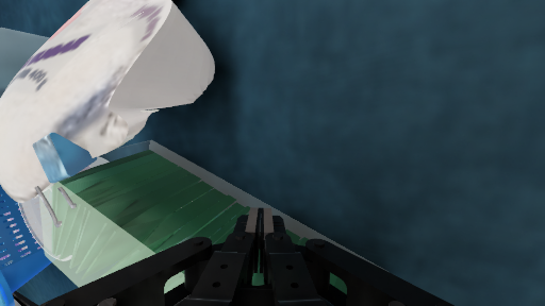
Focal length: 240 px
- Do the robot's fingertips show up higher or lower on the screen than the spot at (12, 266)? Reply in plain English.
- In the camera image, the robot's fingertips appear higher than the spot at (12, 266).
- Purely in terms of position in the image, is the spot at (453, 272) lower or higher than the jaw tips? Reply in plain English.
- The spot at (453, 272) is lower in the image.
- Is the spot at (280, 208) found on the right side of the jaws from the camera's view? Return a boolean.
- true
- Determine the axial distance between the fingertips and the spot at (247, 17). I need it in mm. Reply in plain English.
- Around 44 mm forward.
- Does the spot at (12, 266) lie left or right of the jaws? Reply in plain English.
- It's left for the spot at (12, 266).
